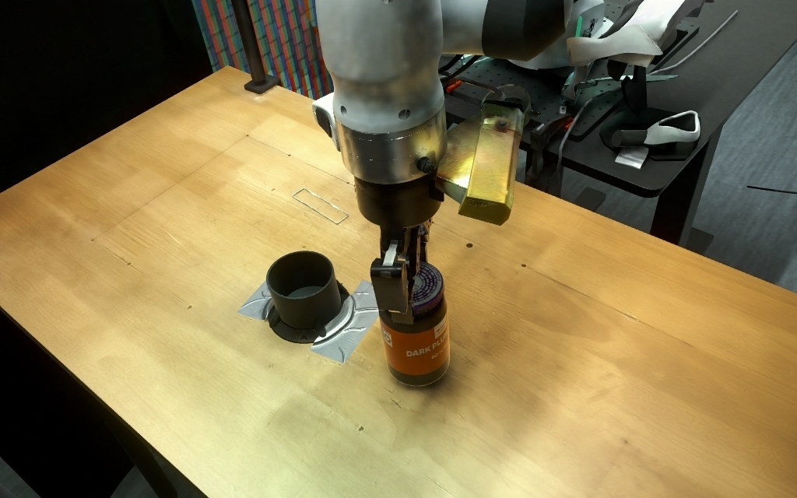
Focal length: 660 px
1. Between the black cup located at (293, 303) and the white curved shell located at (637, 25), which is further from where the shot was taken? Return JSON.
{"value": "white curved shell"}
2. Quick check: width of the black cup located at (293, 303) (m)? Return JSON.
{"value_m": 0.136}
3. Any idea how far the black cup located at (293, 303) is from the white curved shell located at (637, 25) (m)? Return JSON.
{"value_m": 0.591}
